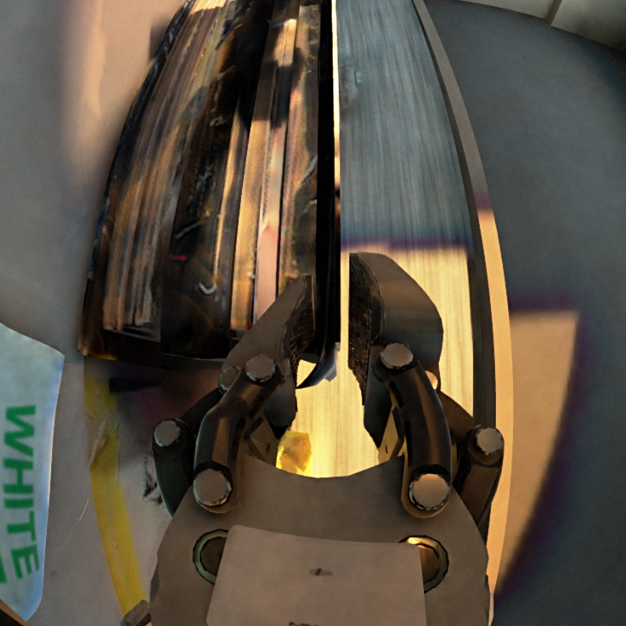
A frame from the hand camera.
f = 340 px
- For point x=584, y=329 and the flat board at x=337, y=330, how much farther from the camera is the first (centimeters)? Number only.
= 58.3
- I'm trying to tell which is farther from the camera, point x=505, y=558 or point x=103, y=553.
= point x=505, y=558
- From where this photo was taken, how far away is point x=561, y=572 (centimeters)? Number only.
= 60.5
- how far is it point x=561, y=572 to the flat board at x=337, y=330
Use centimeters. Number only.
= 118.1
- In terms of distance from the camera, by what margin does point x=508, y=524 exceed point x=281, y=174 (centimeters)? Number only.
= 46.7
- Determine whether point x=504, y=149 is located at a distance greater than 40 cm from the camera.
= yes
